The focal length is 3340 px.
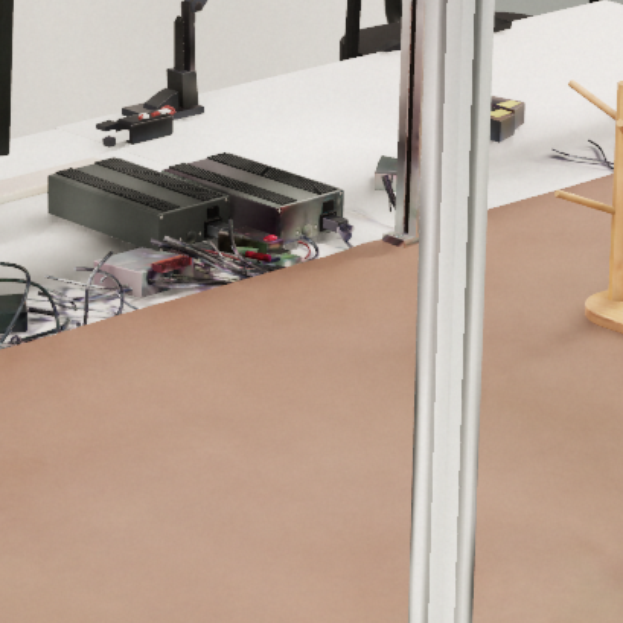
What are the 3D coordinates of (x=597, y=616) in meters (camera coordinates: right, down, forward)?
(0.284, 0.302, 3.302)

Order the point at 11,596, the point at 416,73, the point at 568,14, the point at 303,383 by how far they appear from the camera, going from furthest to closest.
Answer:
1. the point at 568,14
2. the point at 416,73
3. the point at 303,383
4. the point at 11,596

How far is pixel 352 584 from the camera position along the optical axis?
3.363 meters

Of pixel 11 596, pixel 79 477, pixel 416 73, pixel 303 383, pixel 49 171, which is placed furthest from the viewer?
pixel 49 171

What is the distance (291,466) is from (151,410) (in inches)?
9.00

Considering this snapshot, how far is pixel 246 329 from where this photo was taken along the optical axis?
4071 millimetres

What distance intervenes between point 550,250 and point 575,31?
1.200 meters

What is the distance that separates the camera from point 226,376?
3.915 m

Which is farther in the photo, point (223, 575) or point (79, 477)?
point (79, 477)

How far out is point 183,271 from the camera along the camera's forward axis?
13.938 ft

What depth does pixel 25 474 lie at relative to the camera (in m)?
3.620

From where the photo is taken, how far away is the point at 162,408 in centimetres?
381.3

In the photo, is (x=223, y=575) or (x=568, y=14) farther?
(x=568, y=14)

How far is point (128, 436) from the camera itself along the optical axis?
373.1 centimetres

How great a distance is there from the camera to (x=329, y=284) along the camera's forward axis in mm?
4238

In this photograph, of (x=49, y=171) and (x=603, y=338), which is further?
(x=49, y=171)

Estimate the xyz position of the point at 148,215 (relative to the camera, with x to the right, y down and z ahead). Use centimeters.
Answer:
(-21.2, -12.5, 434.9)

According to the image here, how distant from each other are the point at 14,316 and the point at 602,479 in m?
0.794

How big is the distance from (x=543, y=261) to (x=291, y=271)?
336mm

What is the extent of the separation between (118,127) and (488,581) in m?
1.634

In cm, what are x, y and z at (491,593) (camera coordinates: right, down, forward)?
(18.1, 28.3, 334.9)

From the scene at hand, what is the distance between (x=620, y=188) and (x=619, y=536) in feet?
2.400

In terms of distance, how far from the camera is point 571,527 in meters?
3.511
